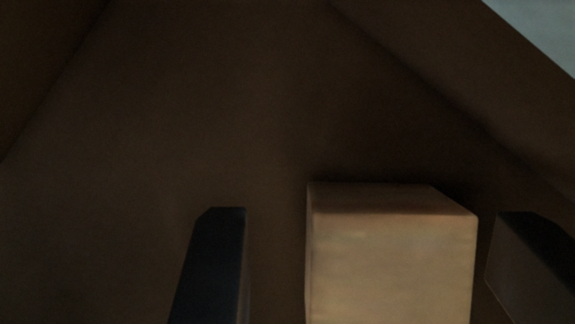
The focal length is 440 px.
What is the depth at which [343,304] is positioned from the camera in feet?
0.261

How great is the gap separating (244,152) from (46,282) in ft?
0.198

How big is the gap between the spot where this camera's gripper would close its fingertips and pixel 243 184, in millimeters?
35

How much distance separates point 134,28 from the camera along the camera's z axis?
0.102 meters

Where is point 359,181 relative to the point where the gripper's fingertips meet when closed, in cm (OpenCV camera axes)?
(0.2, -1.3, 2.0)

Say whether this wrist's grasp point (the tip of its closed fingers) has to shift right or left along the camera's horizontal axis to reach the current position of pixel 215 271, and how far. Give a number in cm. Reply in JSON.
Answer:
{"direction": "left", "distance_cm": 2.6}

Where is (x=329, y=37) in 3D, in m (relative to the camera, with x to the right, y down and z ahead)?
(0.010, -0.029, 0.102)

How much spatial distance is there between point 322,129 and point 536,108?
48mm

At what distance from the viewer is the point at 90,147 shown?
106mm

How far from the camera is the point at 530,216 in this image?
83 mm

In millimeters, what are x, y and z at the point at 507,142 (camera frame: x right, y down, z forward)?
(50, -4, 99)

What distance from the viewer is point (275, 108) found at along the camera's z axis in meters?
0.104

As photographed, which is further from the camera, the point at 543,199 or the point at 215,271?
the point at 543,199

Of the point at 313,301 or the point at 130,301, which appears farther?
the point at 130,301

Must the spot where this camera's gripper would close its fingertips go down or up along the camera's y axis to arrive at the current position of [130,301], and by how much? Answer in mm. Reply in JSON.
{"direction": "down", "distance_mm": 18}

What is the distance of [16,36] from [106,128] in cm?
3.0

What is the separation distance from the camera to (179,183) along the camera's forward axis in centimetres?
10.7

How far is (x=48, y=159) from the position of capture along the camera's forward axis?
0.350ft

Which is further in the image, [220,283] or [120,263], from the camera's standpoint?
[120,263]

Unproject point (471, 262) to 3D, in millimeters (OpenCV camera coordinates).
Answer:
(33, 18, 78)

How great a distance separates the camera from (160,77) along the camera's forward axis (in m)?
0.104

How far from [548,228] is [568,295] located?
0.018 meters

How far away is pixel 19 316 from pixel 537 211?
133 millimetres

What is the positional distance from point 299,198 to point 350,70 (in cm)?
3.3

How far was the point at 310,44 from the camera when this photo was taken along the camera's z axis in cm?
10.2
